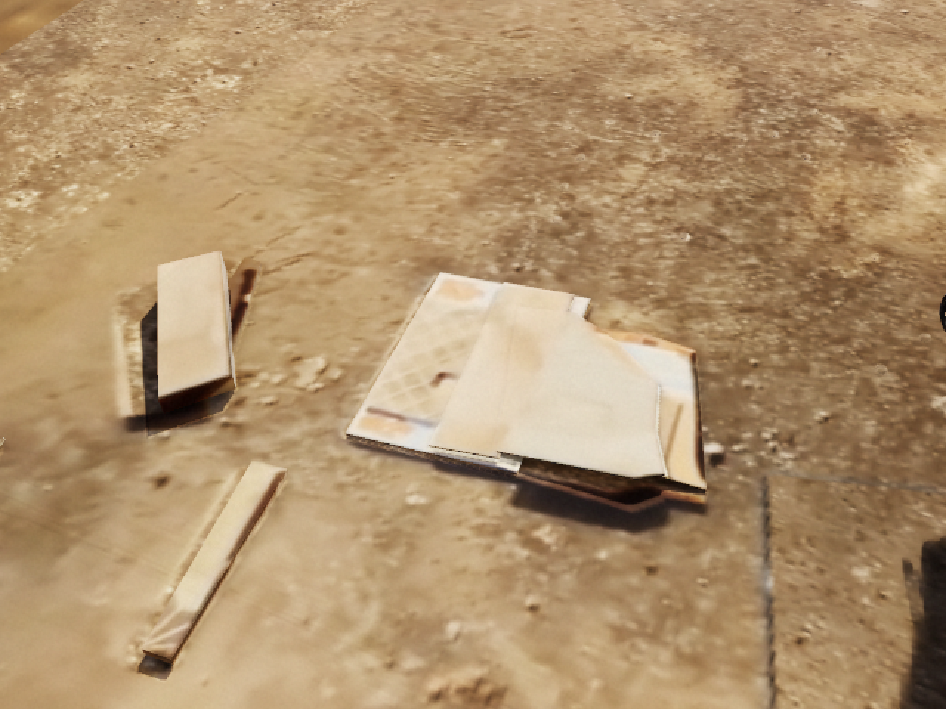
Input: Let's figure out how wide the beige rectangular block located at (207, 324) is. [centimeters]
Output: 10
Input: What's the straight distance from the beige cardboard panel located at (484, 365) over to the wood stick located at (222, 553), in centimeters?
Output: 40
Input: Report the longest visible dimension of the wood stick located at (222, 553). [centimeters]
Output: 25
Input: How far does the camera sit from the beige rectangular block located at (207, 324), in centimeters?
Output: 129
